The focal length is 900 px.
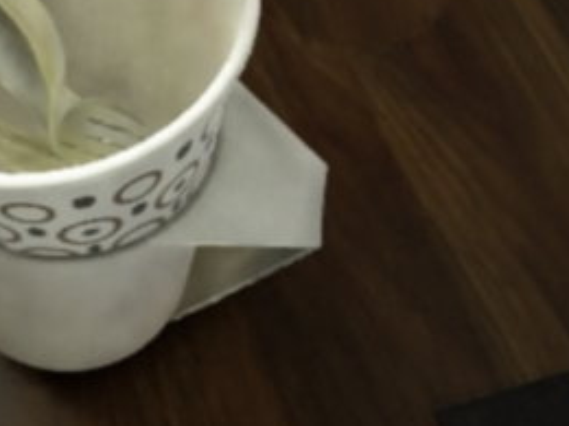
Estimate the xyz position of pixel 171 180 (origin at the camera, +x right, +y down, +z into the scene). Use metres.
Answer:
(-0.024, -0.007, 0.184)

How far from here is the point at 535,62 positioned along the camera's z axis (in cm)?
37.6

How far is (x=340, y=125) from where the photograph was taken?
0.346 m

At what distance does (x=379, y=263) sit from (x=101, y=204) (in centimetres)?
16.7

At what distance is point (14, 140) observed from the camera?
0.205m

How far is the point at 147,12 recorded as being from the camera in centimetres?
22.6

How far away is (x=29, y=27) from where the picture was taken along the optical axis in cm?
19.5

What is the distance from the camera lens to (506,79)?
370 mm

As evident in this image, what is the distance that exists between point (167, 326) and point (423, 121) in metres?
0.129

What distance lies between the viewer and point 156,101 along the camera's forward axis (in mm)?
254

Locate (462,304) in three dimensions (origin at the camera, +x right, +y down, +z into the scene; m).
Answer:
(0.059, 0.031, 0.325)

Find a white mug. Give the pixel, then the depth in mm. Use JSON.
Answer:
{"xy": [77, 300], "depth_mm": 218}

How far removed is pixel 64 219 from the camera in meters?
0.175
